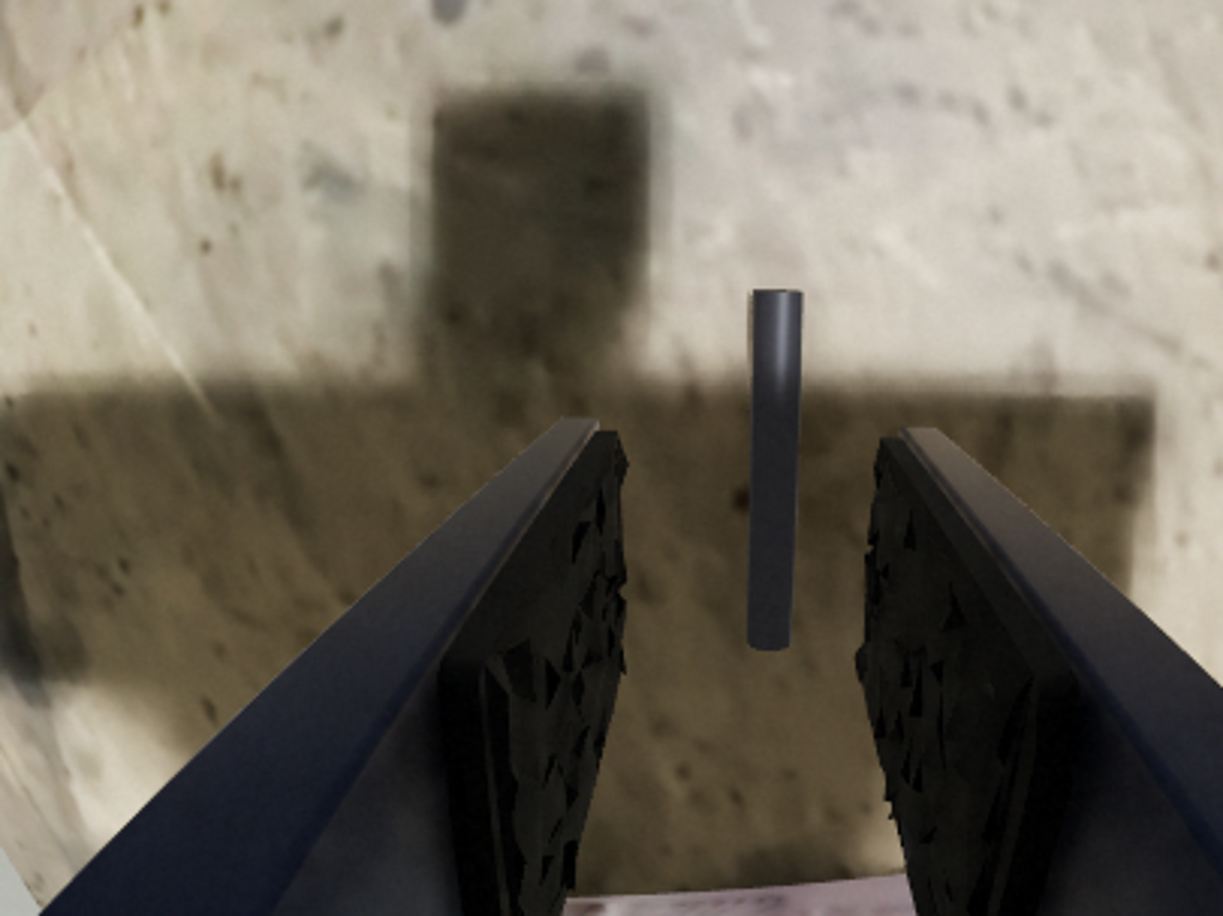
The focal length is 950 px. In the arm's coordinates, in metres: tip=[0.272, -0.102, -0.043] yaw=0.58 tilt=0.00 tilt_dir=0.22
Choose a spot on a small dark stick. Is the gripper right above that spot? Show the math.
Small dark stick: pixel (775, 486)
Going straight down, the gripper lands at: (742, 478)
Offset right in the image ≈ 0.004 m
Offset up in the image ≈ 0.001 m
Image right, in the arm's axes = (cos(yaw), sin(yaw)) = (cos(0.58), sin(0.58)) = (0.836, 0.548)
Image up, in the arm's axes = (-sin(yaw), cos(yaw)) = (-0.548, 0.836)
Move = offset right · image right + offset up · image up = 0.004 · (0.836, 0.548) + 0.001 · (-0.548, 0.836) = (0.003, 0.003) m
Target = tip + move = (0.272, -0.102) + (0.003, 0.003) = (0.275, -0.099) m
Length of the move = √(0.003² + 0.003²) = 0.004 m
Lined up (within 0.02 m)? 0.004 < 0.02, so yes
